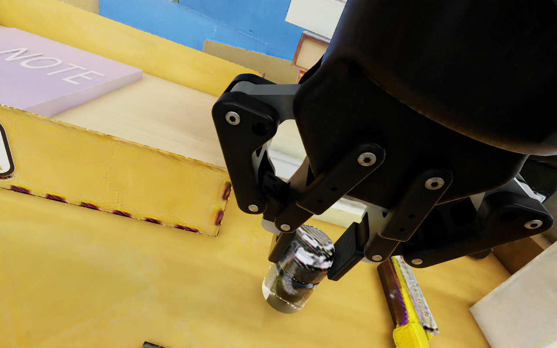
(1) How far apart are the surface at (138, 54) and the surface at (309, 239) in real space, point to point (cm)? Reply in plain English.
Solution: The vector from the surface at (138, 54) to the surface at (309, 239) has a length of 49.7 cm.
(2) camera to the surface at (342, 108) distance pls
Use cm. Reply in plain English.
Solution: Measured from the camera, the surface at (342, 108) is 8.3 cm away.
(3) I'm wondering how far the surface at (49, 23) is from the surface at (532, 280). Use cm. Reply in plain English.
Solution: distance from the surface at (532, 280) to the surface at (49, 23) is roughly 75.2 cm
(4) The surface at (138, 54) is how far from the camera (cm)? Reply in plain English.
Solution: Looking through the camera, the surface at (138, 54) is about 47.7 cm away.
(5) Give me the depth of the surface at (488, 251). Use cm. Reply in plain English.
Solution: As far as I can tell, the surface at (488, 251) is 33.2 cm from the camera.
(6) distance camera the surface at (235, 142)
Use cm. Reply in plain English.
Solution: From the lens, the surface at (235, 142) is about 9.7 cm away.
